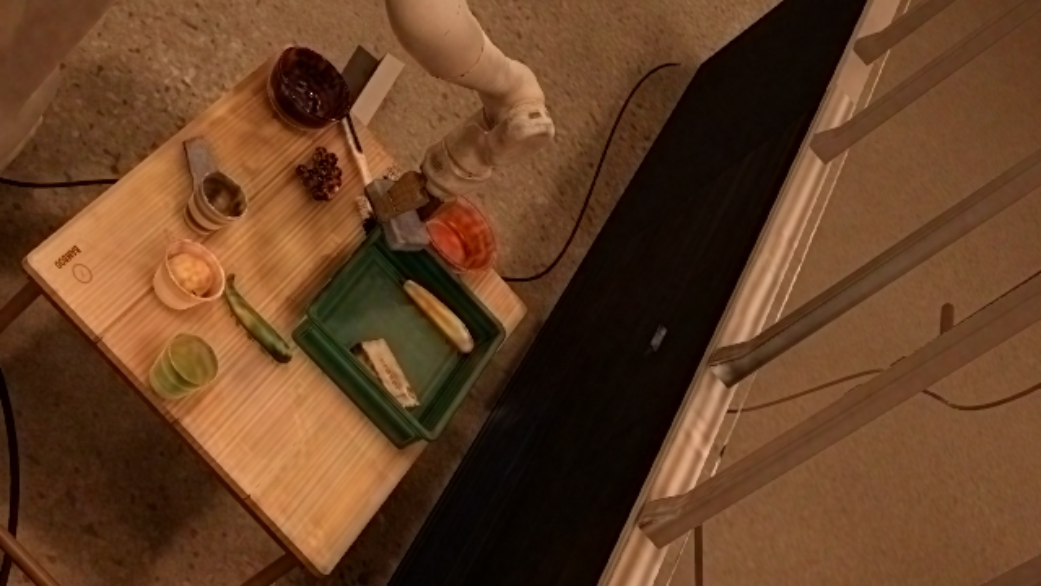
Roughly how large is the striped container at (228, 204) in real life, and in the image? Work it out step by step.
Real span ≈ 9.2 cm
Opposite edges: (199, 234), (234, 180)
Span in the image = √((234 - 199)² + (234 - 180)²) = 64 px
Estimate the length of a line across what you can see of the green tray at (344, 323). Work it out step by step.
Real span ≈ 26.9 cm
Opposite edges: (336, 271), (464, 398)
Span in the image = √((464 - 336)² + (398 - 271)²) = 180 px
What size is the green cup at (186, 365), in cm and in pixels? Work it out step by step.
Real span ≈ 9.2 cm
Opposite edges: (158, 393), (208, 344)
Span in the image = √((208 - 158)² + (393 - 344)²) = 70 px
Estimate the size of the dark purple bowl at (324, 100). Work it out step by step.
Real span ≈ 13.4 cm
Opposite edges: (276, 60), (338, 121)
Span in the image = √((338 - 276)² + (121 - 60)²) = 87 px
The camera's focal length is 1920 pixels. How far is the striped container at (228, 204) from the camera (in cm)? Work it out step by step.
Depth = focal length · real span / span in the image = 1920 · 9.2 / 64 = 276.0 cm
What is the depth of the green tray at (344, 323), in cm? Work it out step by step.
Depth = focal length · real span / span in the image = 1920 · 26.9 / 180 = 286.9 cm
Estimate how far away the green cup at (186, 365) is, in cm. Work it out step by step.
Depth = focal length · real span / span in the image = 1920 · 9.2 / 70 = 252.3 cm
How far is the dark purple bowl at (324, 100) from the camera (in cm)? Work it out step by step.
Depth = focal length · real span / span in the image = 1920 · 13.4 / 87 = 295.7 cm
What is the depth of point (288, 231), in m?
2.907
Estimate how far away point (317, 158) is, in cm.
302.2
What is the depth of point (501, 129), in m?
2.643
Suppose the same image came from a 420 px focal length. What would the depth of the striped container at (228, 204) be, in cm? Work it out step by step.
Depth = focal length · real span / span in the image = 420 · 9.2 / 64 = 60.4 cm
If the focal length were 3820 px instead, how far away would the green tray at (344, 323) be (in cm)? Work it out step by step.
Depth = focal length · real span / span in the image = 3820 · 26.9 / 180 = 570.9 cm
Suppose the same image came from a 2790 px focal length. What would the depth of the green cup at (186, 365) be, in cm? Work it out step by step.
Depth = focal length · real span / span in the image = 2790 · 9.2 / 70 = 366.7 cm
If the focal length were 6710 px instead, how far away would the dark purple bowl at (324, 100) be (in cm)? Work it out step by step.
Depth = focal length · real span / span in the image = 6710 · 13.4 / 87 = 1033.5 cm
